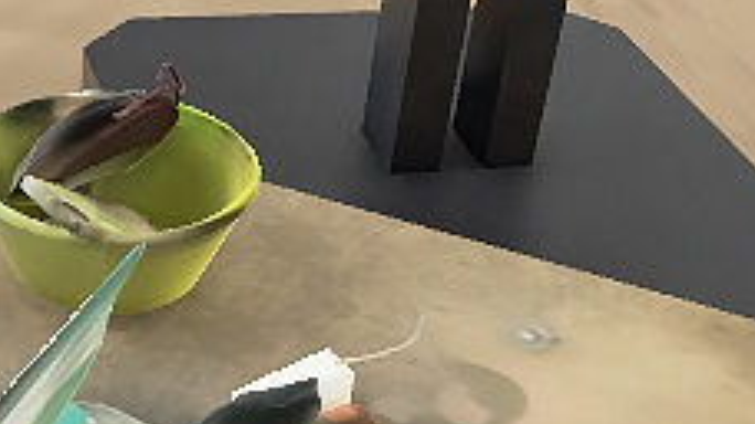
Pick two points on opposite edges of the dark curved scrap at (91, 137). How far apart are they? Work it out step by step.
Physical size: about 4.8 cm
Opposite edges: (76, 106), (109, 175)
Size in pixels = sqrt((109 - 76)^2 + (175 - 106)^2) = 76 px
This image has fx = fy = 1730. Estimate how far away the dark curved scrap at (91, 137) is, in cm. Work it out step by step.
Distance = focal length * physical size / size in pixels = 1730 * 4.8 / 76 = 109.3 cm
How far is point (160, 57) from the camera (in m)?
1.75
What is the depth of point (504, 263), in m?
1.19
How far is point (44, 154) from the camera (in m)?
1.07
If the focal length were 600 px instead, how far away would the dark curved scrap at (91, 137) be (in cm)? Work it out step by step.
Distance = focal length * physical size / size in pixels = 600 * 4.8 / 76 = 37.9 cm
